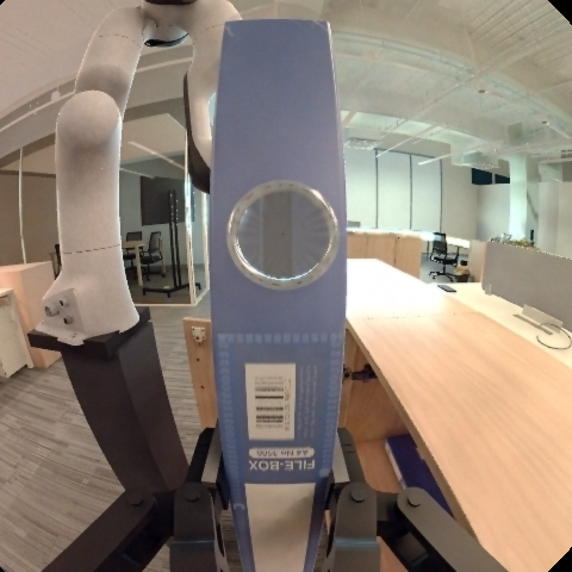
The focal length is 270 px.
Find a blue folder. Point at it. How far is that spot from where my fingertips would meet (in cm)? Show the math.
Where the fingertips would meet: pixel (275, 440), depth ≈ 10.5 cm
Blue folder: pixel (277, 272), depth ≈ 7.0 cm
Ahead = object depth - fingertip depth = 7.0 - 10.5 = -3.5 cm
Right of the fingertips ≈ 0.1 cm
Down from the fingertips ≈ -7.1 cm
Total distance = √(ahead² + right² + down²) = √((-3.5)² + 0.1² + (-7.1)²) = 7.9 cm
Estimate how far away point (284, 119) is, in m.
0.066
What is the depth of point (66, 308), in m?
0.355
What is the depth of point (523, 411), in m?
0.242
